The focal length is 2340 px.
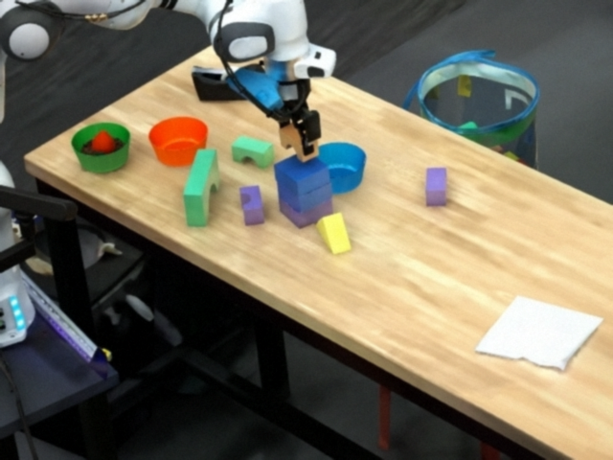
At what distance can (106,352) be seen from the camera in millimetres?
4284

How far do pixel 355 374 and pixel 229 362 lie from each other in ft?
1.01

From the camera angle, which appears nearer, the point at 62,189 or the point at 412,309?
the point at 412,309

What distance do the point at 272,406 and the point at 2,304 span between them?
2.945 ft

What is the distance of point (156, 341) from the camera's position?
5534 millimetres

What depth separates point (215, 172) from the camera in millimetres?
4539

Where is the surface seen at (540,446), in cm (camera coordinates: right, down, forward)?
(39.1, 36.1, 390.7)

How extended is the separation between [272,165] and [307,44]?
0.42 m

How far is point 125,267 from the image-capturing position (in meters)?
5.17

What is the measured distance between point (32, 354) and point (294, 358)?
1411mm

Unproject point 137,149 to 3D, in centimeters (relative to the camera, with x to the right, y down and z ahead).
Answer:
(-34.0, -16.1, 470.4)

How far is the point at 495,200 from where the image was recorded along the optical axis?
446.1 cm

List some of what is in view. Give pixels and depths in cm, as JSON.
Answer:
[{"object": "blue block", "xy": [310, 174], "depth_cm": 438.5}, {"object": "white paper sheet", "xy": [527, 326], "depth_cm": 414.3}, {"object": "purple arch", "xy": [249, 200], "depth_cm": 448.6}, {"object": "orange bowl", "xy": [183, 136], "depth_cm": 471.2}, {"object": "bigger green arch", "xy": [197, 206], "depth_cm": 444.3}, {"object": "orange arch", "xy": [289, 135], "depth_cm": 439.1}]

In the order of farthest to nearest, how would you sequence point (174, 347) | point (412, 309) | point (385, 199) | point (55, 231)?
1. point (174, 347)
2. point (55, 231)
3. point (385, 199)
4. point (412, 309)

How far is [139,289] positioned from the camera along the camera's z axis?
5.27m

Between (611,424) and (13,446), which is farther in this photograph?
(13,446)

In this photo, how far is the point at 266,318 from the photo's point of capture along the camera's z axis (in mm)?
4394

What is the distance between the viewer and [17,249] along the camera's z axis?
375.6 cm
